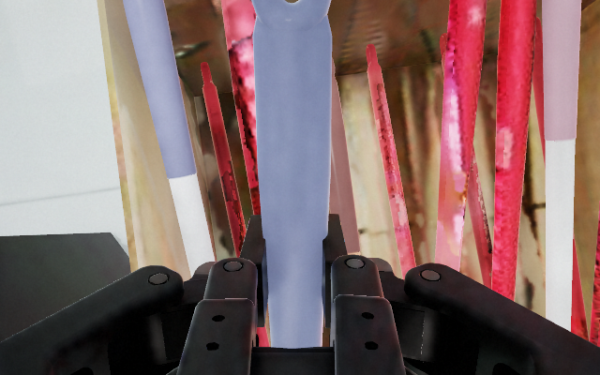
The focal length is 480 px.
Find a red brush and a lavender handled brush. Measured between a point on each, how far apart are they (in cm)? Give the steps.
Red brush: pixel (521, 43), depth ≈ 28.2 cm
Lavender handled brush: pixel (155, 79), depth ≈ 26.1 cm
Offset in the image plane ≈ 21.2 cm
Depth offset = 28.2 − 26.1 = 2.1 cm
Distance = √(offset in the image plane² + depth offset²) = √(21.2² + 2.1²) = 21.3 cm
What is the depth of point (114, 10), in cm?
27.6
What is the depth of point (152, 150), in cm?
31.2
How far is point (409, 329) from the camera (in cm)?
11.9
